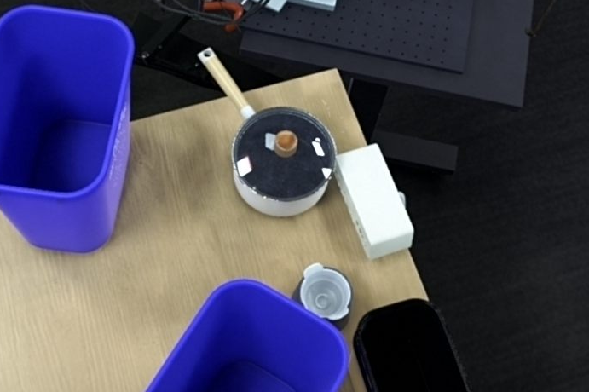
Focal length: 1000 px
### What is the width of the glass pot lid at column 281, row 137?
0.6ft

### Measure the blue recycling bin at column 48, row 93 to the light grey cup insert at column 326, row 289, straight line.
1.8ft

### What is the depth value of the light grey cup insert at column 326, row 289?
5.2ft

